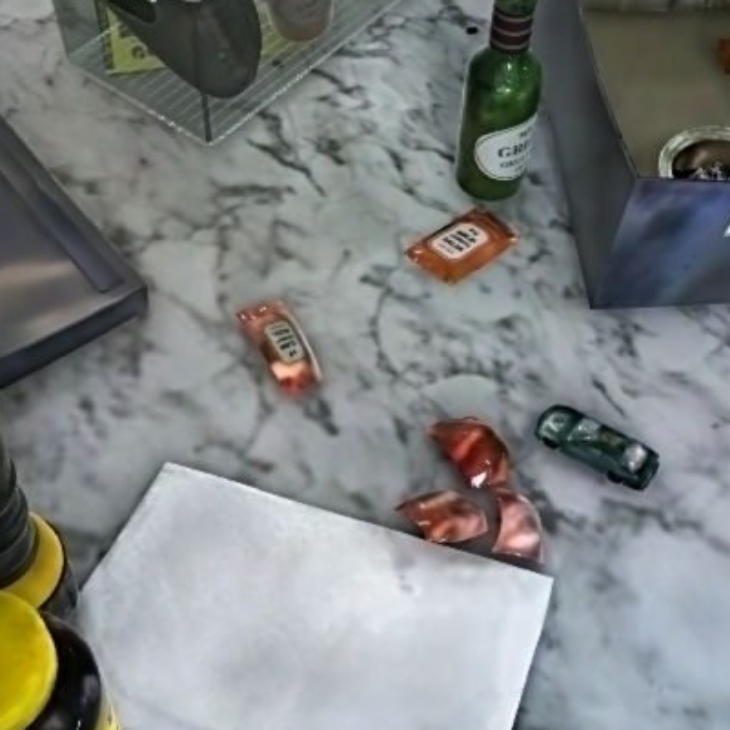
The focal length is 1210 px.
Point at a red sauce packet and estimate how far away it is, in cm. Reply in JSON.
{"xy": [457, 244], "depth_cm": 79.2}
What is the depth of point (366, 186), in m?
0.83
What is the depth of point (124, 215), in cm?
79.8
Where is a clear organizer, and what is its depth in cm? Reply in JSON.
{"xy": [272, 26], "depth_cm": 82.4}
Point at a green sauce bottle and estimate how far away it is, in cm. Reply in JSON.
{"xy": [503, 106], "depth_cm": 75.8}
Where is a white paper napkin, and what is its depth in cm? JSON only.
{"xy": [386, 623], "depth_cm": 62.2}
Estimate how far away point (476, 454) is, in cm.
67.7
